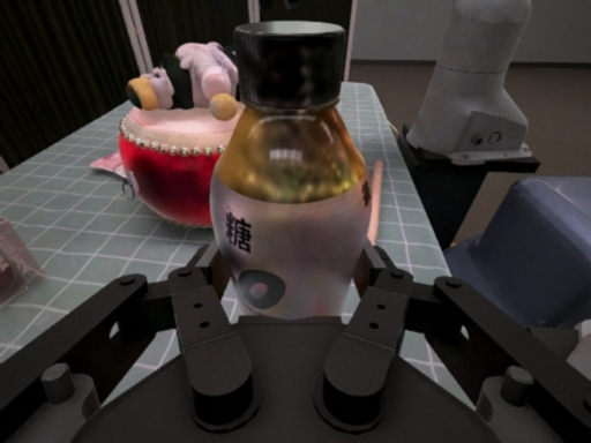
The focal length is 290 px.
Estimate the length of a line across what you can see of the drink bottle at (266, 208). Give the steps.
Actual size ≈ 5.7 cm
Opposite edges: (210, 208), (371, 208)
Size in pixels = 371 - 210 = 161 px
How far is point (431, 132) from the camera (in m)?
0.53
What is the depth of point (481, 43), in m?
0.43
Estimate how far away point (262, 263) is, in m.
0.10
